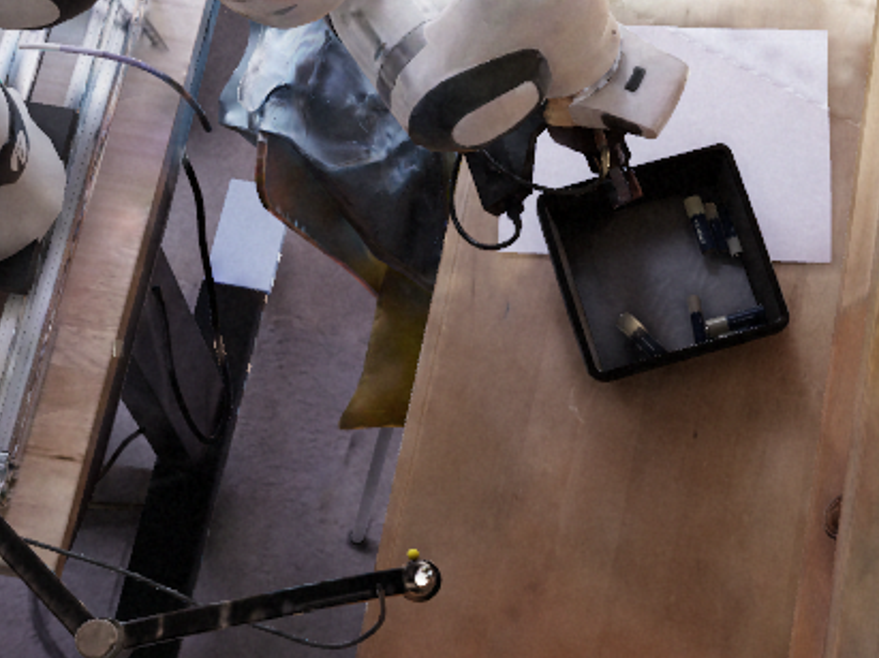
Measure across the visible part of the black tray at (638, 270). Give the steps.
Physical span ≈ 17.1 cm
Edge pixels: (560, 292), (761, 233)
Apparent span = √((761 - 560)² + (292 - 233)²) = 209 px
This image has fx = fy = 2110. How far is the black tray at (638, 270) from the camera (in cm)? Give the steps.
Distance = focal length · physical span / apparent span = 2110 · 17.1 / 209 = 172.6 cm
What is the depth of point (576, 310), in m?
1.703
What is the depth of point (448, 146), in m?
1.501
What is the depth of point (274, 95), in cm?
180.0
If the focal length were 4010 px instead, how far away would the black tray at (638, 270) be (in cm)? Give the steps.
Distance = focal length · physical span / apparent span = 4010 · 17.1 / 209 = 328.1 cm
